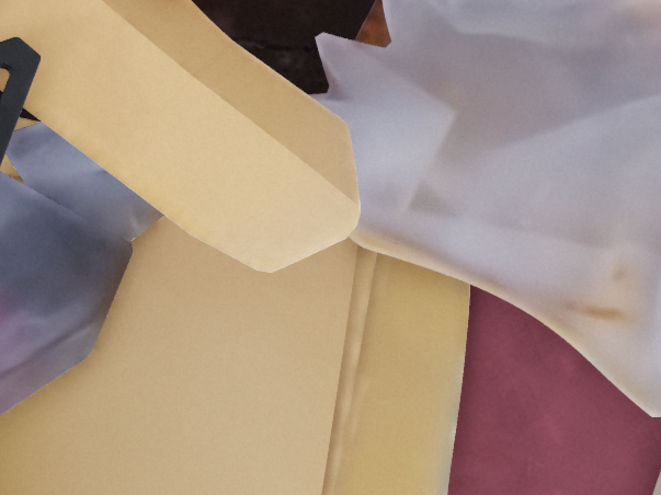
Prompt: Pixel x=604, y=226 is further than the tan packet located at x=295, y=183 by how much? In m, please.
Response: 0.355

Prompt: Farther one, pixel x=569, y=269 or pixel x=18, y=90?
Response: pixel x=569, y=269

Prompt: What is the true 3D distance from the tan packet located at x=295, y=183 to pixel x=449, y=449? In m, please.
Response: 0.376

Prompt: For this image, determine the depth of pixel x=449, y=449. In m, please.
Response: 1.103

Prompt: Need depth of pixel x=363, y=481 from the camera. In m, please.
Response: 1.083

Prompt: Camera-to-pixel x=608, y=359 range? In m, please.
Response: 1.145

